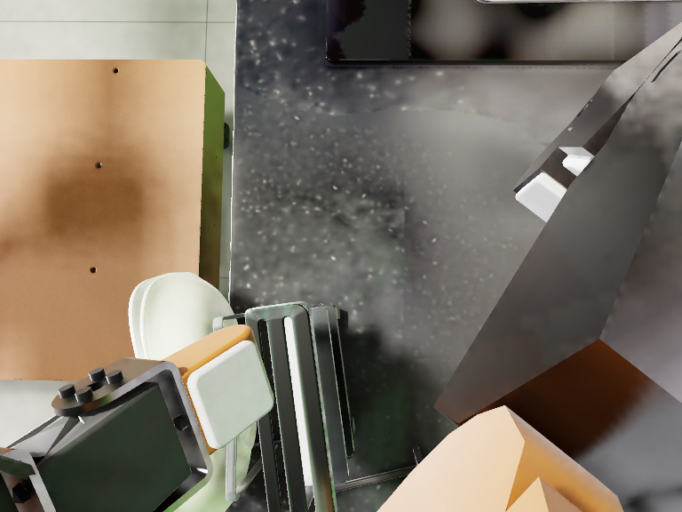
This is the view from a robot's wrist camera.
1. Work out how far the dark grey rack near (325, 396) is from the camera's viewpoint. Tell me briefly.
40.0 cm or so.
2. how far away is point (148, 454) from the camera in this shot
Tell me briefly.
About 14.9 cm.
3. How far away does point (256, 189) sit from the point where this was shot? Tell me briefly.
About 57.1 cm from the camera.
